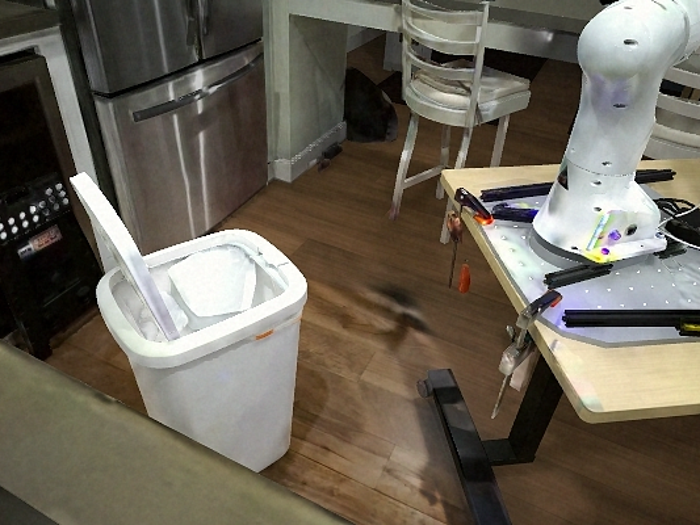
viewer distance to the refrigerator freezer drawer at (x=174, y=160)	190cm
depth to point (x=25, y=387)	45cm
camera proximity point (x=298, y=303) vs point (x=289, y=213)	point (x=298, y=303)
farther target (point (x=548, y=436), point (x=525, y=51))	point (x=525, y=51)
